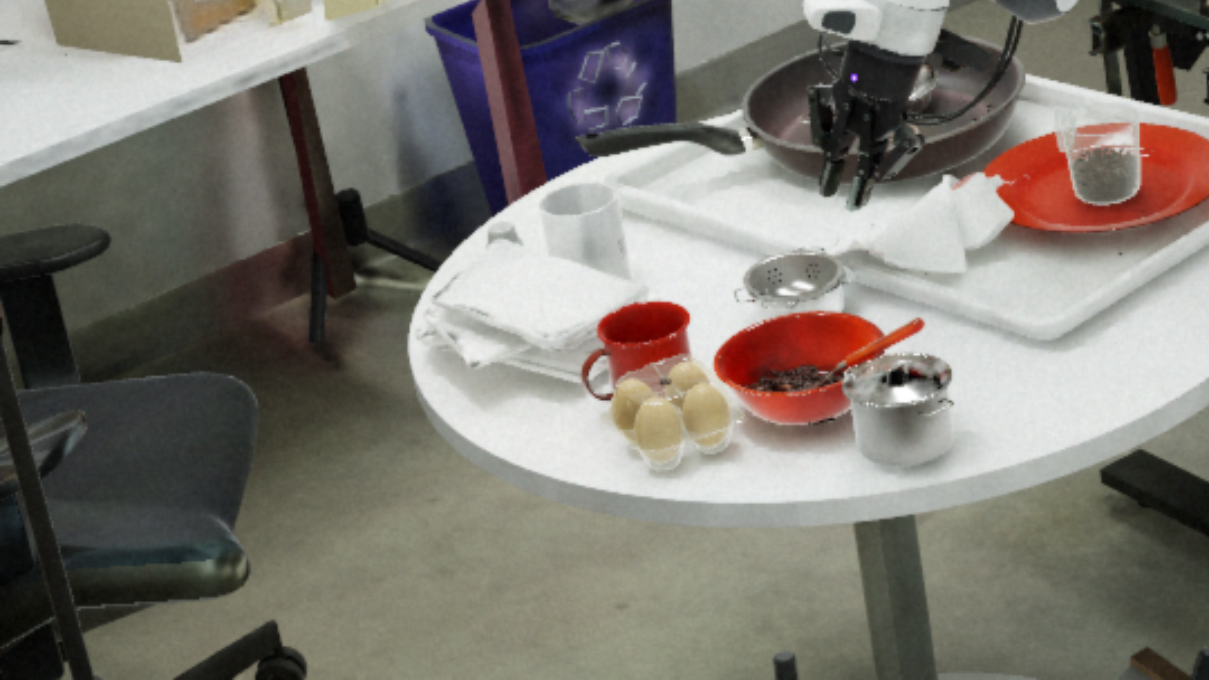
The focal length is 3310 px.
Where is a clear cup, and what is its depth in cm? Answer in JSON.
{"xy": [1113, 133], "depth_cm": 342.6}
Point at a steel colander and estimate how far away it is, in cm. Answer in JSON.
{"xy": [791, 280], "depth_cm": 331.6}
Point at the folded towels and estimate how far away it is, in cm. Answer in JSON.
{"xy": [507, 287], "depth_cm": 326.6}
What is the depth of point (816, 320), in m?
3.161
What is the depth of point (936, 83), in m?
3.723
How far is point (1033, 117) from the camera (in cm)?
362.5
